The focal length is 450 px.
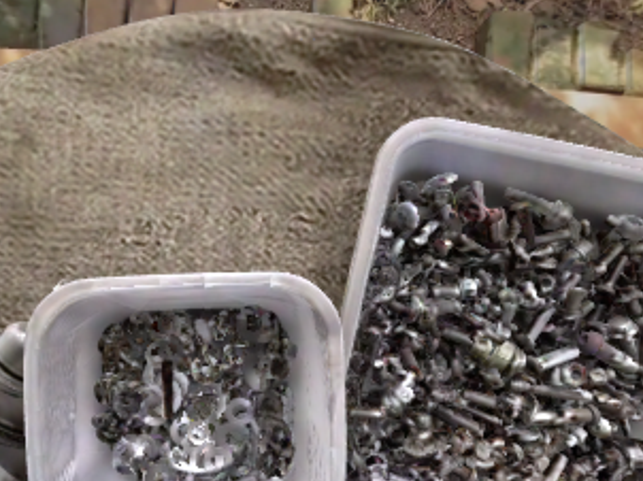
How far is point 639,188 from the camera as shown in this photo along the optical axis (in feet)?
0.67

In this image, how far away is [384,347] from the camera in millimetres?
184

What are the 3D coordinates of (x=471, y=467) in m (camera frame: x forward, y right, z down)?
(0.182, 0.055, 0.093)

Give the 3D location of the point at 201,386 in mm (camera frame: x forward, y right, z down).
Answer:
(179, -55, 65)

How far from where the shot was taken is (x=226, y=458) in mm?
171

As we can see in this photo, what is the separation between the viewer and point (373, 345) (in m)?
0.18

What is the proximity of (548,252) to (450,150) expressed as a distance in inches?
2.37

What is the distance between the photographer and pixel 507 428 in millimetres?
188

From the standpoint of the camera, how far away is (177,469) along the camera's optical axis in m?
0.17

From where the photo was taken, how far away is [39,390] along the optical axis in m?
0.12

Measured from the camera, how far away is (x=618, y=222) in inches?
8.29

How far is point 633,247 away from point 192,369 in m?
0.19

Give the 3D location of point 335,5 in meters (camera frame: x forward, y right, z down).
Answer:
(1.205, -0.003, -0.549)

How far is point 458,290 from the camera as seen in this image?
18.7 cm
